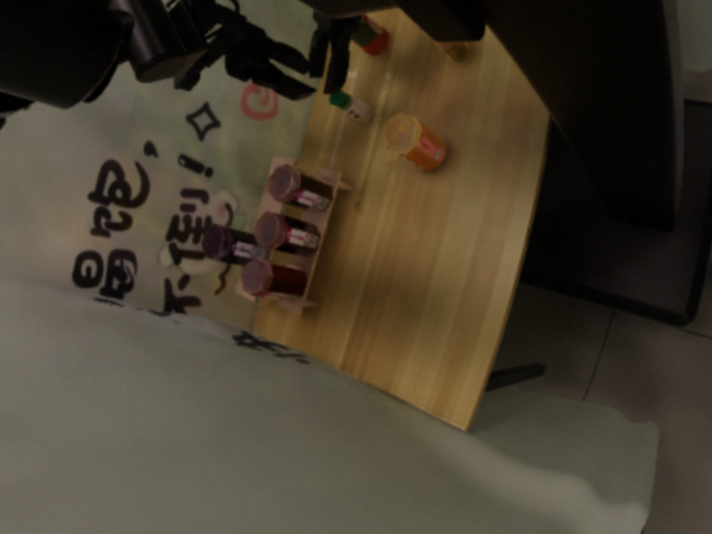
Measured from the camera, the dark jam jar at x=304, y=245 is 91.6 centimetres away.
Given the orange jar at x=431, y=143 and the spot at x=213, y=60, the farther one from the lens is the orange jar at x=431, y=143.
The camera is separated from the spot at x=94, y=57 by 27.2 centimetres.
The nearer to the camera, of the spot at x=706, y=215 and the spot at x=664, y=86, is the spot at x=664, y=86.
